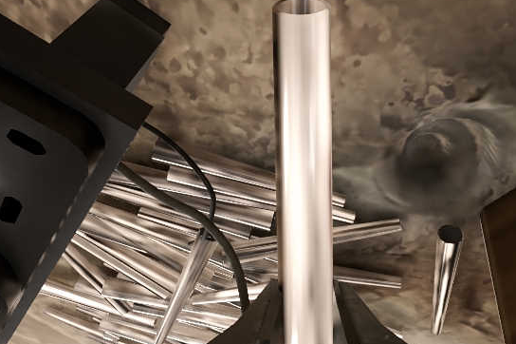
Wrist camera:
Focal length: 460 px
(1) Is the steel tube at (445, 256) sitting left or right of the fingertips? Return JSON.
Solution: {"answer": "right"}
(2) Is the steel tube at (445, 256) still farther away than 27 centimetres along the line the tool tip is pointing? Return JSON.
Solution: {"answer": false}
